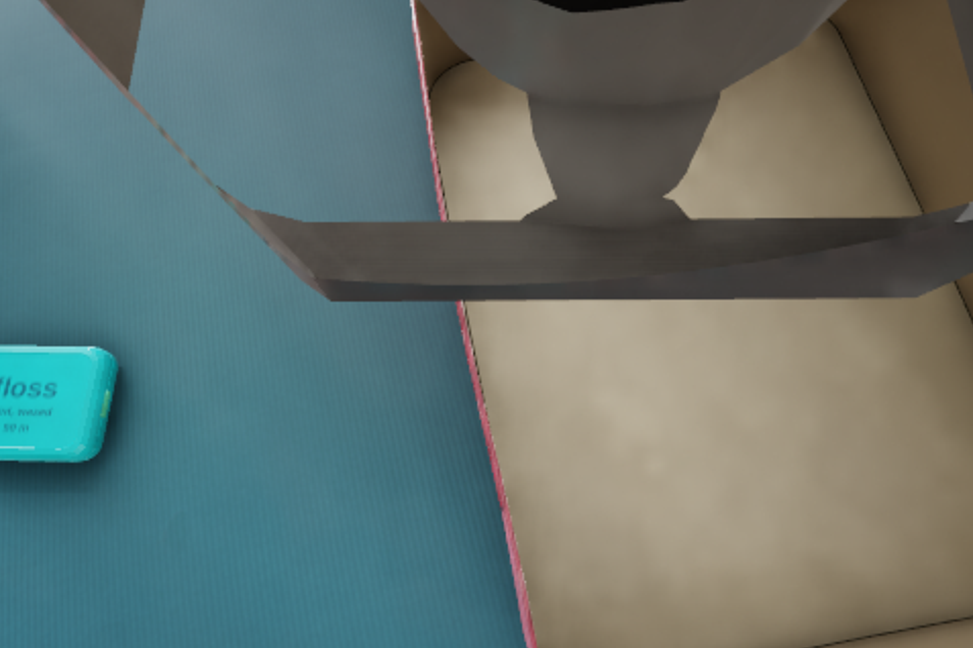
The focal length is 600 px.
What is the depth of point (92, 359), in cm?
21.9
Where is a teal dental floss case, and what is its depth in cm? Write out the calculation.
Location: (29, 390)
Endpoints: (30, 460), (33, 346)
Size in pixels = sqrt((33 - 30)^2 + (460 - 346)^2) = 114 px
Actual size ≈ 4.1 cm
Depth = focal length * actual size / size in pixels = 600 * 4.1 / 114 = 21.6 cm
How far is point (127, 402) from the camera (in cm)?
22.7
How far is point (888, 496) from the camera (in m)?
0.20
